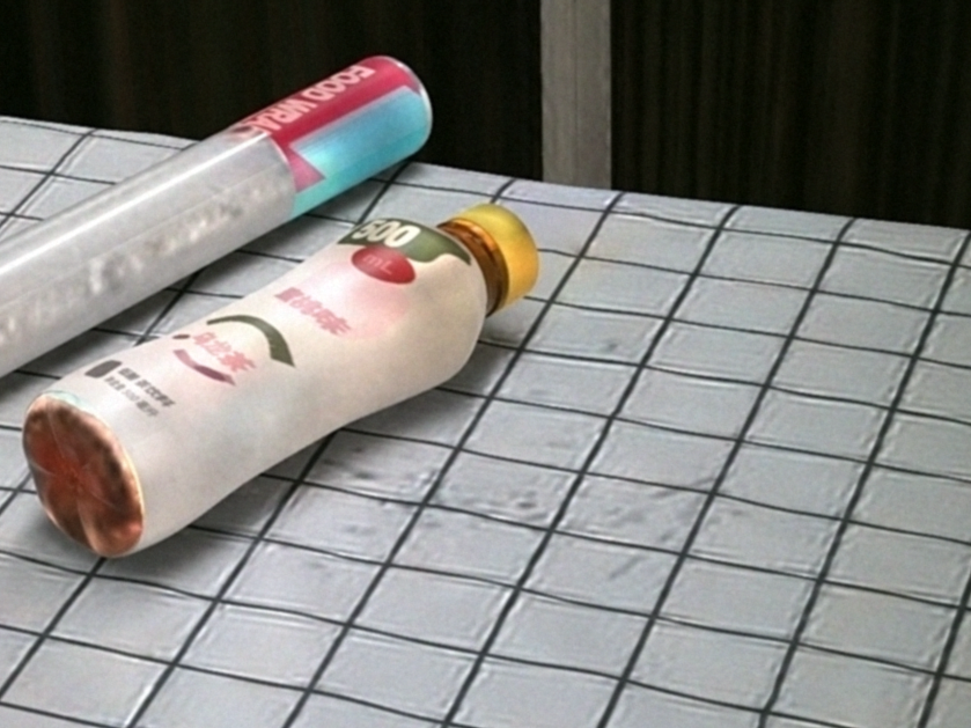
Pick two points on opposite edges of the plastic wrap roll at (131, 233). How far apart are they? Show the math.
Real size ≈ 4.6 cm
Endpoints: (108, 187), (159, 290)
Size in the image = √((159 − 108)² + (290 − 187)²) = 115 px
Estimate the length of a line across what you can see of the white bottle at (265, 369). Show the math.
Real size ≈ 5.8 cm
Endpoints: (232, 303), (305, 446)
Size in the image = √((305 − 232)² + (446 − 303)²) = 161 px
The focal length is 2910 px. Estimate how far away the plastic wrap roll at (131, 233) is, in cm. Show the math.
Depth = focal length × real size ÷ size in the image = 2910 × 4.6 ÷ 115 = 116.4 cm
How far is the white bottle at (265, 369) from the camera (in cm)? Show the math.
Depth = focal length × real size ÷ size in the image = 2910 × 5.8 ÷ 161 = 104.8 cm
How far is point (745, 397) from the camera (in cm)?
109.2
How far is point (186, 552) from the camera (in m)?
1.020
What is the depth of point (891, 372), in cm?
110.6
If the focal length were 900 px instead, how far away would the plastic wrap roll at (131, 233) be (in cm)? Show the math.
Depth = focal length × real size ÷ size in the image = 900 × 4.6 ÷ 115 = 36.0 cm
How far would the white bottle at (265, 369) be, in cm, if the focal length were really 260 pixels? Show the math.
Depth = focal length × real size ÷ size in the image = 260 × 5.8 ÷ 161 = 9.4 cm
